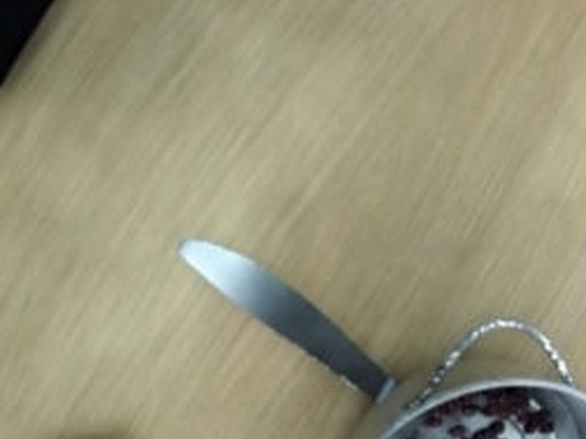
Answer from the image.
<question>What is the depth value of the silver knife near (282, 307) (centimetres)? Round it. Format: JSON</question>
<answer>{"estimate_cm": 23}</answer>
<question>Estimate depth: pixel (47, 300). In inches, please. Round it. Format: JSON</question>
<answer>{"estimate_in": 9}</answer>
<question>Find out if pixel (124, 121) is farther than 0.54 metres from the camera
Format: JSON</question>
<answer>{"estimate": false}</answer>
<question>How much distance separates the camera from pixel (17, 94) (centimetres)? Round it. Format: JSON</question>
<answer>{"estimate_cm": 24}</answer>
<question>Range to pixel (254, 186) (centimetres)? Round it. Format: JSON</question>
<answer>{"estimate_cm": 24}</answer>
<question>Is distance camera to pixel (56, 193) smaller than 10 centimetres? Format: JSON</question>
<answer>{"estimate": false}</answer>
